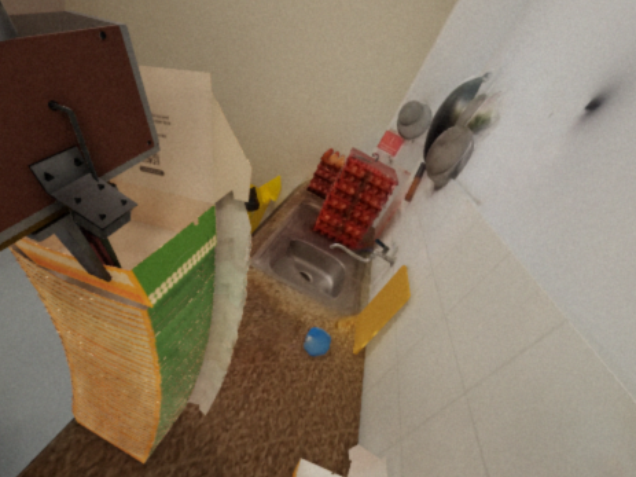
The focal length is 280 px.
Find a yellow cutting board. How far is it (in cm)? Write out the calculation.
Location: (382, 309)
Opposite edges: (354, 340), (407, 279)
Size in pixels = sqrt((407 - 354)^2 + (340 - 279)^2) = 81 px
Real size: about 30.3 cm
Distance from the camera = focal length * real size / size in pixels = 280 * 30.3 / 81 = 104.7 cm
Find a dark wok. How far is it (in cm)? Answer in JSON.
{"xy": [459, 95], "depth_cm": 116.7}
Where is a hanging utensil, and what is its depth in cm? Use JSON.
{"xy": [477, 102], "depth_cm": 103.0}
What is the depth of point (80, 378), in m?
0.447
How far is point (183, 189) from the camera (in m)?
0.311
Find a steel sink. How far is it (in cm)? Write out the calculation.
Location: (296, 239)
Opposite edges: (272, 234), (357, 278)
Size in pixels = sqrt((357 - 272)^2 + (278 - 234)^2) = 96 px
Real size: about 47.0 cm
Distance from the camera = focal length * real size / size in pixels = 280 * 47.0 / 96 = 137.1 cm
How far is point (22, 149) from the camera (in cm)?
14.3
